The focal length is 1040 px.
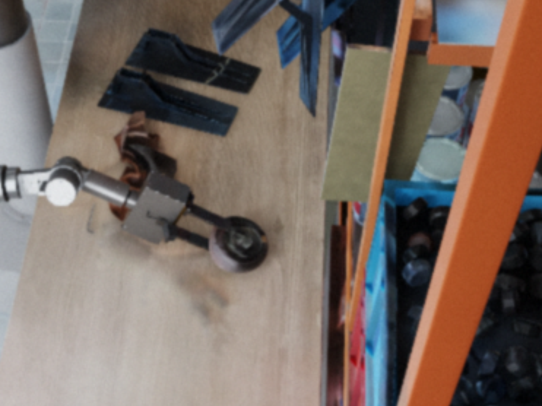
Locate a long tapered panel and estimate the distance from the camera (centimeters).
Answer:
[310,64], 178.2 centimeters

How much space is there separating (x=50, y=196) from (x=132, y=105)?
457 mm

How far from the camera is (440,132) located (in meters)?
1.96

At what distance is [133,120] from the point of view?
7.485 ft

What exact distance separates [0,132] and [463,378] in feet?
4.75

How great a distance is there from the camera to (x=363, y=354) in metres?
1.68

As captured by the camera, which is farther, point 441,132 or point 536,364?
point 441,132

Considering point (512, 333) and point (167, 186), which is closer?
point (512, 333)

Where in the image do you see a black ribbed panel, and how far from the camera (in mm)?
(145, 54), 2415 mm

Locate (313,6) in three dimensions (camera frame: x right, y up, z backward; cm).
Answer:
(6.9, 32.4, -173.2)

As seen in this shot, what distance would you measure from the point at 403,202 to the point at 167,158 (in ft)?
2.45

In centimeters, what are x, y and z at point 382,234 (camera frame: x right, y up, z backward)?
(16.5, -4.7, -156.4)

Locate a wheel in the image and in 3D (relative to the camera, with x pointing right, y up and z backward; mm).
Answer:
(233, 251), at (-74, -96, -2029)

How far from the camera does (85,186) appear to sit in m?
1.97

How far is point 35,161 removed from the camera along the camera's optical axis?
2.54m

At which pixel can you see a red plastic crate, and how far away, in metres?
(357,405), 1.830 metres

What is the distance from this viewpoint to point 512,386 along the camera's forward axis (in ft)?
4.50

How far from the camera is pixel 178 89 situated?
2.34m

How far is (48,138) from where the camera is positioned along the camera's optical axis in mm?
2525

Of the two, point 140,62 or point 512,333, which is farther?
point 140,62

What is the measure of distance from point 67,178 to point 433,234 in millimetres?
712
